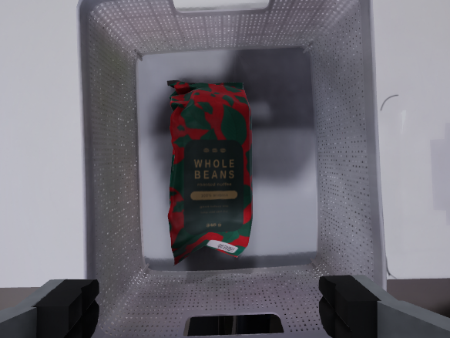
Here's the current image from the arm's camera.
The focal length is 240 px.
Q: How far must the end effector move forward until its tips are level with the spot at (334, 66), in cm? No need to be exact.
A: It's 19 cm.
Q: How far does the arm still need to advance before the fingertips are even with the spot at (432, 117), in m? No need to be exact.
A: Still 0.25 m.
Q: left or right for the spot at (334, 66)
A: Right, I think.
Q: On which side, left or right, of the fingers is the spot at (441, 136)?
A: Right, no doubt.
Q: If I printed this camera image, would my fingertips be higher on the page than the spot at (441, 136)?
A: No.
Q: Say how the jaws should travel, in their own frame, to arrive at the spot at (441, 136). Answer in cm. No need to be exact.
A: Go 34 cm right, 8 cm up and 25 cm forward.
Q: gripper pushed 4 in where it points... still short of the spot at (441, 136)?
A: Yes.
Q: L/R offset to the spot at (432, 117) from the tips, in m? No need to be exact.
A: Just about 0.32 m right.
